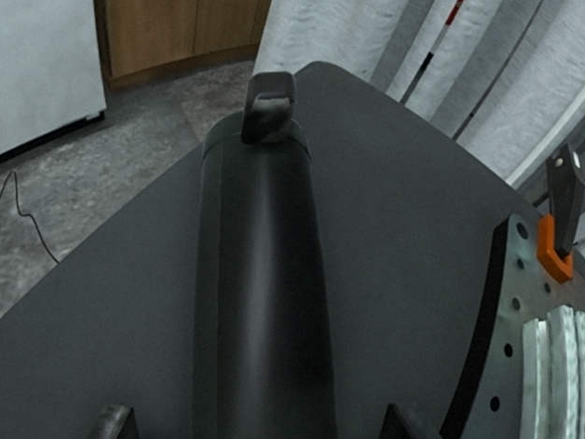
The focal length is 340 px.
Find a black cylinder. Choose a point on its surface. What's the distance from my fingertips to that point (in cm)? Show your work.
Where the fingertips would meet: at (259, 429), depth ~ 7.4 cm
Black cylinder: at (245, 369), depth ~ 6.7 cm
Forward = object depth - fingertip depth = 6.7 - 7.4 = -0.7 cm
Right of the fingertips ~ -0.4 cm
Down from the fingertips ~ -2.4 cm
Total distance = sqrt(forward**2 + right**2 + down**2) = sqrt((-0.7)**2 + (-0.4)**2 + (-2.4)**2) = 2.5 cm
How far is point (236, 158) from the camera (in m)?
0.102
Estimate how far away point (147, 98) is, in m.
1.318
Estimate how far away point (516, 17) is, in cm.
36.4
